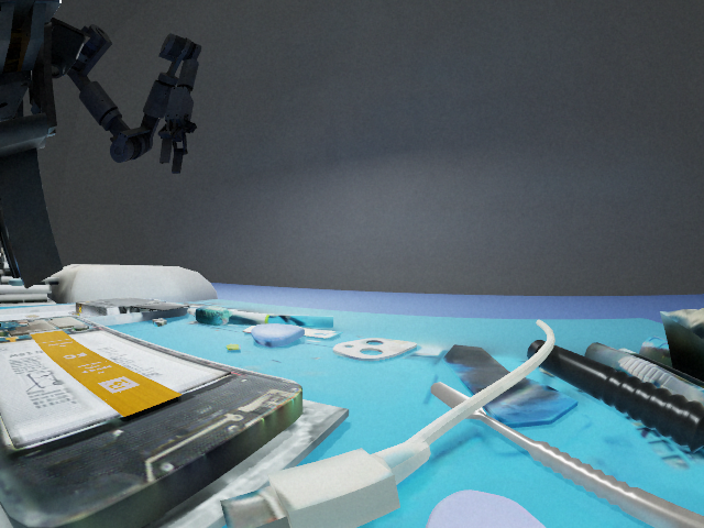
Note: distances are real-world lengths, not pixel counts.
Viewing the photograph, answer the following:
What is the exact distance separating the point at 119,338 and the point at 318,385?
0.08 metres

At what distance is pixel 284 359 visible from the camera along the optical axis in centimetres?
13.1

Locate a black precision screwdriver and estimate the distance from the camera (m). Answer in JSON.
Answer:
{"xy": [631, 389], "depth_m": 0.055}

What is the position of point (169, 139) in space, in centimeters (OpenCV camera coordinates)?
(-41.9, -28.7, 59.2)

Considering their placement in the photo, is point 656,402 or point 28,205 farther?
point 28,205

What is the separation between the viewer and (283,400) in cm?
6.5

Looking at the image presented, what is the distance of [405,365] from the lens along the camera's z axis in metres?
0.12

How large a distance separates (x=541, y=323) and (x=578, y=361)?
6.2 cm

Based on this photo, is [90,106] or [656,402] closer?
[656,402]

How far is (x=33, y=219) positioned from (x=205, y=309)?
0.13 metres

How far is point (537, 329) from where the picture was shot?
18.4 cm

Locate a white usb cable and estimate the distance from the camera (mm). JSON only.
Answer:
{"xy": [341, 483], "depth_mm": 41}

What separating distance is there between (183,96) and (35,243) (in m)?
0.70

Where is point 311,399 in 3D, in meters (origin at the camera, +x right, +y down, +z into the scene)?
(-0.012, 0.042, 0.089)

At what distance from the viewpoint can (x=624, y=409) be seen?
0.06m

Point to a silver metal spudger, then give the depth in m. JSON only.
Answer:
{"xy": [557, 458], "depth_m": 0.043}

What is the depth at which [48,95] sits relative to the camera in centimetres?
6.9

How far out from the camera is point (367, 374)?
11.4cm

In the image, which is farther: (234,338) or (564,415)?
(234,338)

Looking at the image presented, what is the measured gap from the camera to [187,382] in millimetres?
67
